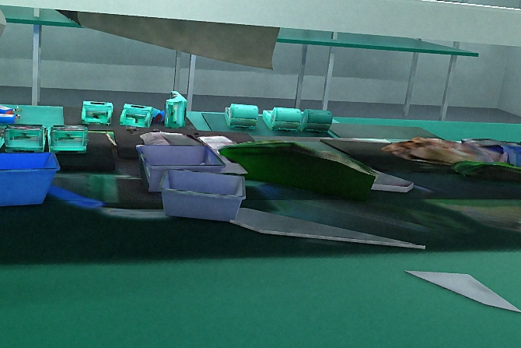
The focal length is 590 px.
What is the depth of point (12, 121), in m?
1.505
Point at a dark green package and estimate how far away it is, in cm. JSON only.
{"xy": [333, 179], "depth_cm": 119.1}
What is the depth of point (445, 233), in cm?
106.3
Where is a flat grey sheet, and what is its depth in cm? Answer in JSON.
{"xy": [291, 229], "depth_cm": 100.1}
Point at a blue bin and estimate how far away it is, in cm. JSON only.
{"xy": [2, 171], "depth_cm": 97.4}
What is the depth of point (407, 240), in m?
1.019
